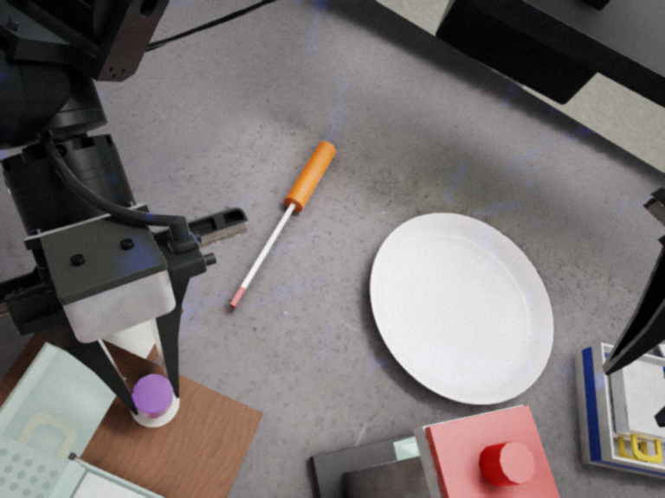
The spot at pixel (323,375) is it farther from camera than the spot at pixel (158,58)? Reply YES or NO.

NO.

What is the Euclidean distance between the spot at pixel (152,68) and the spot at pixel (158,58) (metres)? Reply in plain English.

My estimate is 0.015 meters.

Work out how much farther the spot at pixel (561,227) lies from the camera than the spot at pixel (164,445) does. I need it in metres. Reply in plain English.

0.280 meters more distance.

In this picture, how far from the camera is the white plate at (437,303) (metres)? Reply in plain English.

0.528 meters.

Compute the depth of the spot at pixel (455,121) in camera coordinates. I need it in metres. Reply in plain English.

Roughly 0.643 meters.

